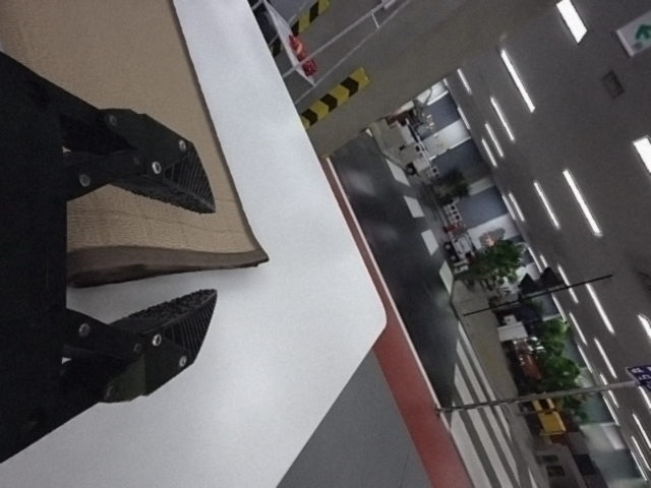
Point column 223, row 393 appears at a camera distance of 0.220 metres.
The depth of point column 257, row 116 is 0.445 metres.
Of point column 132, row 405 and point column 363, row 425, the one nearer the lens is point column 132, row 405.
The z-distance from the camera to point column 115, row 393 is 0.098 metres.
